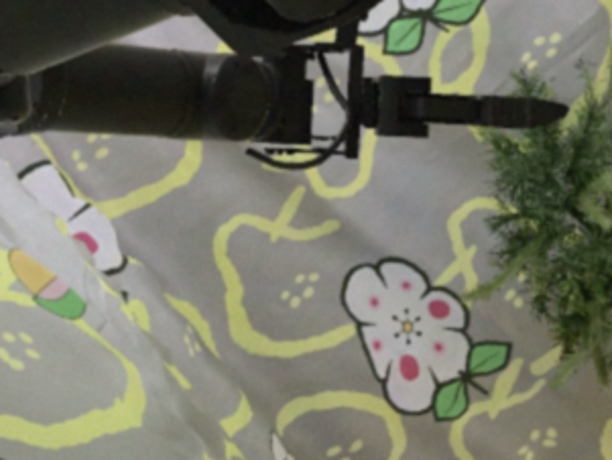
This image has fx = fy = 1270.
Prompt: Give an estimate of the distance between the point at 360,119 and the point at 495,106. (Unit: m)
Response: 0.120 meters.

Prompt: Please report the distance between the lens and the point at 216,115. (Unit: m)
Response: 1.057 meters.

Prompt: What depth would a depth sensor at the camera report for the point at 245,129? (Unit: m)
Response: 1.081 meters.

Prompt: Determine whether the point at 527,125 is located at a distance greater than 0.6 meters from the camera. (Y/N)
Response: Y.

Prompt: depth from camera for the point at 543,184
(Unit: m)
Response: 1.197 meters.

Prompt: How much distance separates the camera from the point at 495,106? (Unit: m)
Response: 1.141 meters.

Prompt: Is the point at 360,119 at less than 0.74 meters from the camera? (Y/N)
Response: N.

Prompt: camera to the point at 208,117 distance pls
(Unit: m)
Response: 1.062 meters.

